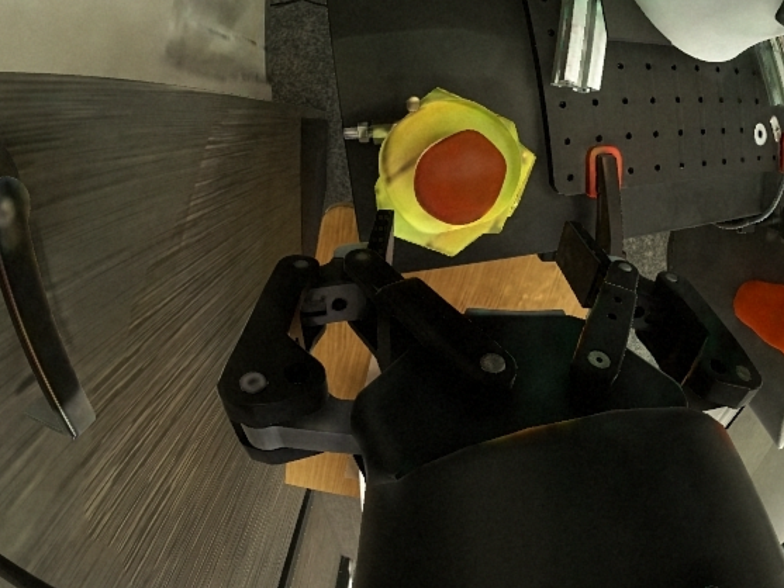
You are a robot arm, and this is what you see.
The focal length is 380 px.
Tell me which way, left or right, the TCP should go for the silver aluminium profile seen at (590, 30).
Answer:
Right
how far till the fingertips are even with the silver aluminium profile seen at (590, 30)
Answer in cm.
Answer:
Around 8.7 centimeters
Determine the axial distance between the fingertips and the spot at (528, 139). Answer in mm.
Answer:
Around 101 millimeters
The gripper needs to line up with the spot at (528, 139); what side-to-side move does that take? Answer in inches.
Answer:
Right: 2.0 inches
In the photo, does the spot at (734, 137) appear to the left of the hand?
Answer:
No
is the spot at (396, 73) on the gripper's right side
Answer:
No
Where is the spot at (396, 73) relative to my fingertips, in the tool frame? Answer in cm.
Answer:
Left: 4.2 centimeters, up: 6.0 centimeters and forward: 11.1 centimeters
